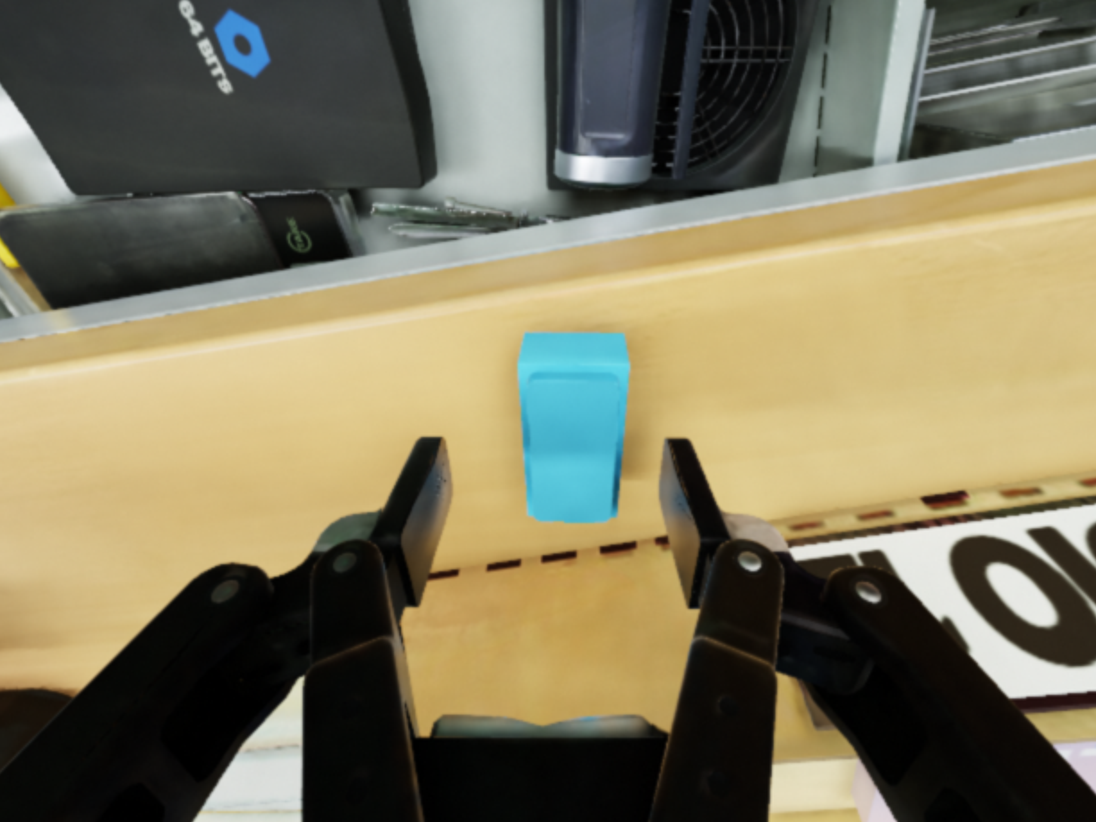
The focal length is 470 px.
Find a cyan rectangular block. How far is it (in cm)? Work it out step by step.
Position in the image: (566, 400)
Edge pixels: (521, 426), (624, 428)
Size in pixels = √((624 − 521)² + (428 − 426)²) = 103 px
Physical size ≈ 3.2 cm
Depth = focal length × physical size / size in pixels = 470 × 3.2 / 103 = 14.6 cm
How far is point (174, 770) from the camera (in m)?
0.070
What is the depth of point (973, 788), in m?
0.060
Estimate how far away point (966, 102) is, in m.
0.256
